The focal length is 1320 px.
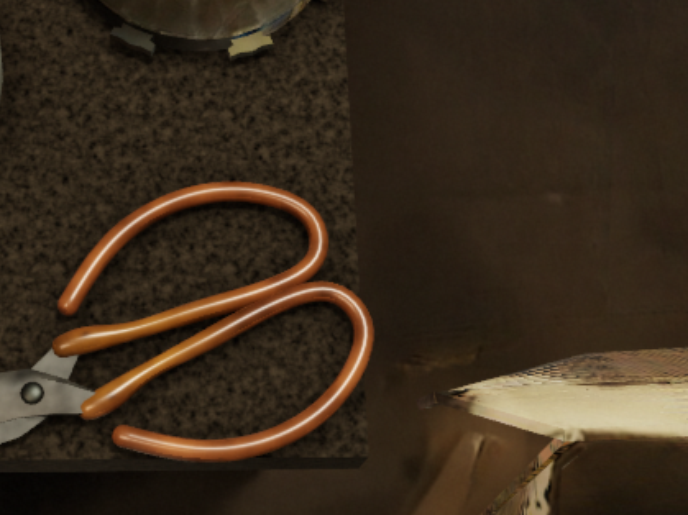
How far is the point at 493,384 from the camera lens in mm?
477

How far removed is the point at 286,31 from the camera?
0.530 metres

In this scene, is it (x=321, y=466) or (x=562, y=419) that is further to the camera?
(x=321, y=466)

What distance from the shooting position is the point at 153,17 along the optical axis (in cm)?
51.1

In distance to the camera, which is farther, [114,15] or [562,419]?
[114,15]

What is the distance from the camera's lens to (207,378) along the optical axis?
48.0 cm

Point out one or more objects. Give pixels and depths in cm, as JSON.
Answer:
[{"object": "circular metal ring", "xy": [250, 25], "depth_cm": 51.6}]

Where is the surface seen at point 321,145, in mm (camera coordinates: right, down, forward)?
(-9, -44, 516)

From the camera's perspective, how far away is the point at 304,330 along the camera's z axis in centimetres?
49.1

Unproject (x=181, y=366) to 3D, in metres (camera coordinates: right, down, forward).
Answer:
(-0.059, 0.040, 0.480)

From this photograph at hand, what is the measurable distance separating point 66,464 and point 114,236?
84mm

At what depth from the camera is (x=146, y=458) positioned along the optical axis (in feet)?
1.532

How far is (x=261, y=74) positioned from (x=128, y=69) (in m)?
0.053

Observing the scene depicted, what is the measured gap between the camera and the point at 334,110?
52.2 centimetres

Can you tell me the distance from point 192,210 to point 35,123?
0.232 ft

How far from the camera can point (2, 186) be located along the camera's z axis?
492mm

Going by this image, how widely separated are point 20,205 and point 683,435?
0.817 feet
